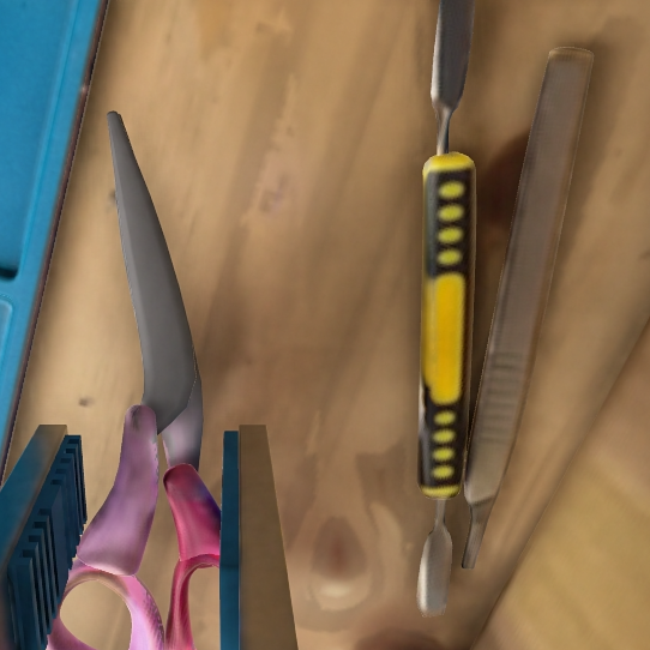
[INFO] width of the scalpel handle at (503, 408) (centimetres): 1.1
[INFO] length estimate for the scalpel handle at (503, 408) (centimetres): 12.3
